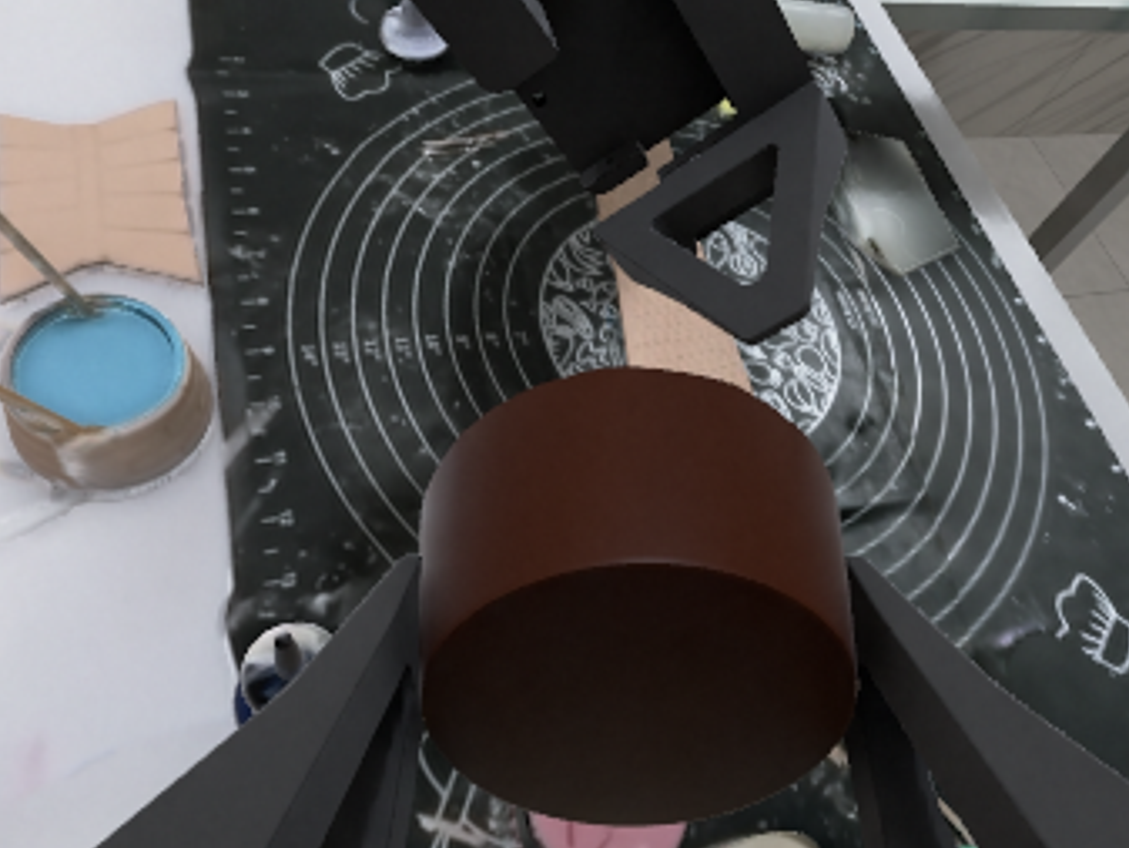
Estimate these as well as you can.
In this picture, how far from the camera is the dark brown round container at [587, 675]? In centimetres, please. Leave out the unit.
10.9
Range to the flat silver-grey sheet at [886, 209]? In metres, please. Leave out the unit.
0.479
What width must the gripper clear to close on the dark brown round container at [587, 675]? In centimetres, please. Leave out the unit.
5.4
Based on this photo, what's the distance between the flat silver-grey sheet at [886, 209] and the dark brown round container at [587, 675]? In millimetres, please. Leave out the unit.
425
